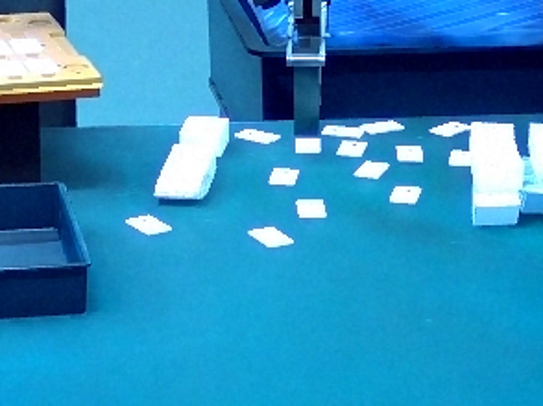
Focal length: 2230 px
Say which is more distant from the camera: the black tray located at (6,227) or the point at (429,379).
(1) the black tray located at (6,227) (2) the point at (429,379)
(1) the black tray located at (6,227)

Which of the two, the point at (84,344) or the point at (377,141), is further from the camera?
(1) the point at (84,344) (2) the point at (377,141)
(2) the point at (377,141)

Estimate the camera's range to the point at (217,399).
(1) 144 cm (2) 652 cm (3) 1390 cm (4) 306 cm
(1) 144 cm

What depth would a depth sensor at the camera report for the point at (503,39)?
(1) 360 cm (2) 214 cm
(2) 214 cm

Could you estimate how far the point at (283,264) is from the camera?
(1) 167 cm (2) 97 cm
(1) 167 cm

More than 300 cm between the camera and the point at (523,357)?
(1) No (2) Yes
(1) No

